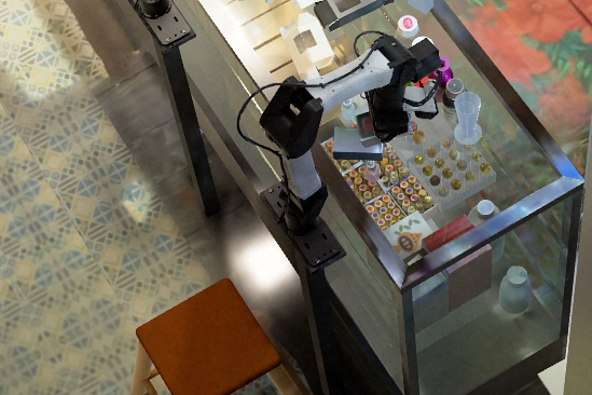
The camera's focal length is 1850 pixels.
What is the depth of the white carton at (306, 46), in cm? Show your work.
True size ~ 8.5 cm
Endpoints: (290, 54), (326, 37)
Size in pixels = sqrt((326 - 290)**2 + (54 - 37)**2) = 40 px
Distance = focal length * true size / size in pixels = 1850 * 8.5 / 40 = 393.1 cm
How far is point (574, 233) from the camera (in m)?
3.90
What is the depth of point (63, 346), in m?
4.70
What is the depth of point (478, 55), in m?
3.88
